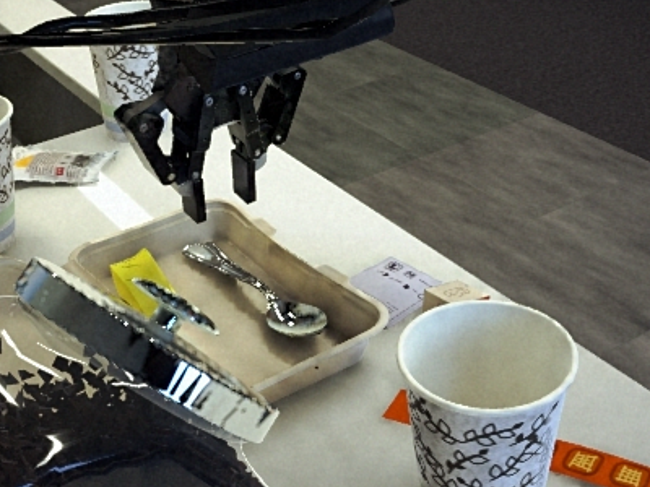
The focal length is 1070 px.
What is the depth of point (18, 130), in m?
1.426
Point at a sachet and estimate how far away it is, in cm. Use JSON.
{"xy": [30, 169], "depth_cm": 94.9}
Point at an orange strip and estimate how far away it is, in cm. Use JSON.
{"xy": [641, 484], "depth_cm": 59.2}
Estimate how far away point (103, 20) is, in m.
0.615
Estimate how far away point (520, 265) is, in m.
2.365
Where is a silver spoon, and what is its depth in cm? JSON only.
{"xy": [301, 315], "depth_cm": 73.8}
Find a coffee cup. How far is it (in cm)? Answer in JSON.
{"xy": [481, 481], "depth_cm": 51.7}
